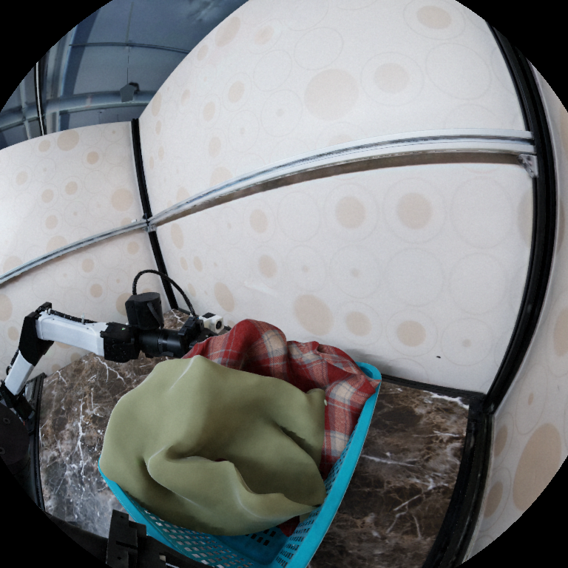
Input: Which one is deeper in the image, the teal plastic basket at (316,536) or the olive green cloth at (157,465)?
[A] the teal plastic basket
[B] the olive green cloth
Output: B
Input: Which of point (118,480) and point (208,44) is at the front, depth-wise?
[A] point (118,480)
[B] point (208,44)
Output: A
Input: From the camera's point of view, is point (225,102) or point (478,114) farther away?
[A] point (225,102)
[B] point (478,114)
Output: A
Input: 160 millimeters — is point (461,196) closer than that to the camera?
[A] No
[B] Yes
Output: A
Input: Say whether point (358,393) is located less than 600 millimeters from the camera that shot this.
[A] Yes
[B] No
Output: A
